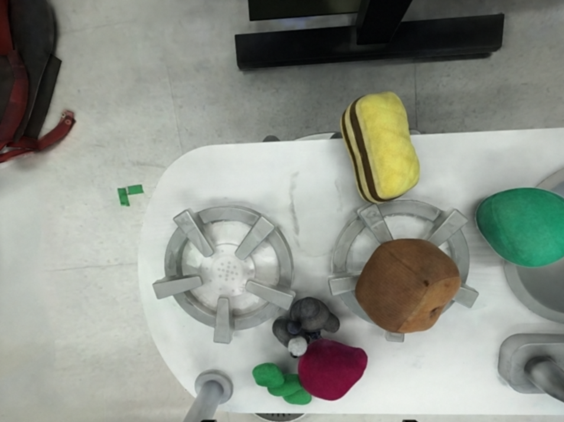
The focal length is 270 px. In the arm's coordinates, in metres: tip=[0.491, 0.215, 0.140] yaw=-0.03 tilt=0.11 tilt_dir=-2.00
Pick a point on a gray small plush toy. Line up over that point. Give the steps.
Gray small plush toy: pixel (314, 317)
Spot straight below the gripper: (310, 314)
Gap right in the picture: about 0.003 m
Gap up in the picture: about -0.009 m
Picture right, in the arm's axes = (cos(yaw), sin(yaw)) = (cos(-0.03), sin(-0.03)) = (1.000, -0.030)
Picture up, in the arm's axes = (-sin(yaw), cos(yaw)) = (0.030, 1.000)
Move = gap right * picture right + gap up * picture up = 0.003 * (1.000, -0.030) + (-0.009) * (0.030, 1.000) = (0.003, -0.009) m
New position = tip + move = (0.491, 0.215) + (0.003, -0.009) = (0.494, 0.206) m
Distance to move = sqrt(0.003^2 + (-0.009)^2) = 0.009 m
Already lined up (within 0.02 m)? 0.009 < 0.02, so yes
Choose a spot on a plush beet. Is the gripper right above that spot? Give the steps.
Plush beet: pixel (317, 366)
Spot straight below the gripper: (310, 314)
Gap right in the picture: about 0.008 m
Gap up in the picture: about -0.051 m
Picture right, in the arm's axes = (cos(yaw), sin(yaw)) = (cos(-0.03), sin(-0.03)) = (1.000, -0.030)
Picture up, in the arm's axes = (-sin(yaw), cos(yaw)) = (0.030, 1.000)
Move = gap right * picture right + gap up * picture up = 0.008 * (1.000, -0.030) + (-0.051) * (0.030, 1.000) = (0.006, -0.051) m
New position = tip + move = (0.491, 0.215) + (0.006, -0.051) = (0.497, 0.164) m
Distance to move = sqrt(0.006^2 + (-0.051)^2) = 0.051 m
Lined up (within 0.02 m)? 0.051 >= 0.02, so no
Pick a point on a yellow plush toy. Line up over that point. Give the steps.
Yellow plush toy: pixel (387, 156)
Spot straight below the gripper: (310, 314)
Gap right in the picture: about 0.058 m
Gap up in the picture: about 0.137 m
Picture right, in the arm's axes = (cos(yaw), sin(yaw)) = (cos(-0.03), sin(-0.03)) = (1.000, -0.030)
Picture up, in the arm's axes = (-sin(yaw), cos(yaw)) = (0.030, 1.000)
Move = gap right * picture right + gap up * picture up = 0.058 * (1.000, -0.030) + 0.137 * (0.030, 1.000) = (0.062, 0.135) m
New position = tip + move = (0.491, 0.215) + (0.062, 0.135) = (0.553, 0.350) m
Distance to move = sqrt(0.062^2 + 0.135^2) = 0.149 m
Already lined up (within 0.02 m)? 0.149 >= 0.02, so no
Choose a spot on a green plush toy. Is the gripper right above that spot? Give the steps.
Green plush toy: pixel (557, 227)
Spot straight below the gripper: (310, 314)
Gap right in the picture: about 0.186 m
Gap up in the picture: about 0.084 m
Picture right, in the arm's axes = (cos(yaw), sin(yaw)) = (cos(-0.03), sin(-0.03)) = (1.000, -0.030)
Picture up, in the arm's axes = (-sin(yaw), cos(yaw)) = (0.030, 1.000)
Move = gap right * picture right + gap up * picture up = 0.186 * (1.000, -0.030) + 0.084 * (0.030, 1.000) = (0.189, 0.078) m
New position = tip + move = (0.491, 0.215) + (0.189, 0.078) = (0.680, 0.293) m
Distance to move = sqrt(0.189^2 + 0.078^2) = 0.204 m
Lined up (within 0.02 m)? 0.204 >= 0.02, so no
